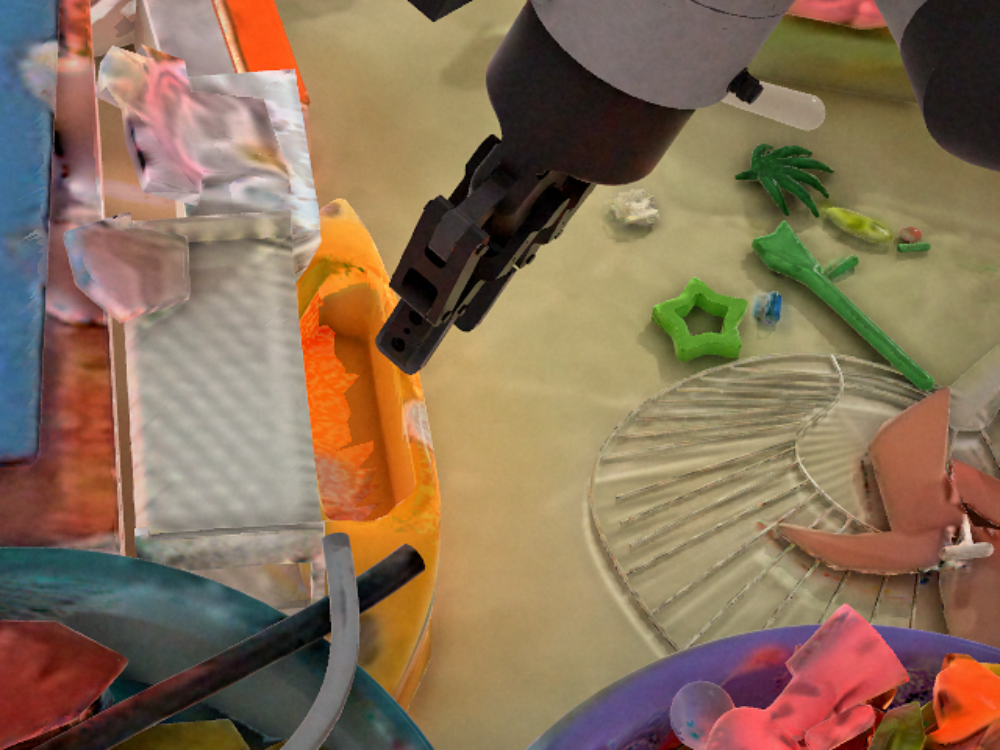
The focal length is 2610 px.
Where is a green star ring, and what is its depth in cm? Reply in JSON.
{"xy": [733, 310], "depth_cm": 129.9}
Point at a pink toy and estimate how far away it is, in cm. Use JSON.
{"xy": [822, 717], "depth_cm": 99.2}
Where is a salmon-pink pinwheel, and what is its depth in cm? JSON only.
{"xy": [964, 580], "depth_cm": 120.8}
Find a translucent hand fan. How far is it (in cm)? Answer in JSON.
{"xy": [808, 478], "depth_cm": 125.0}
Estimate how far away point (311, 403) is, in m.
1.253
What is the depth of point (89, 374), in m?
1.116
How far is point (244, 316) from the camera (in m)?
1.139
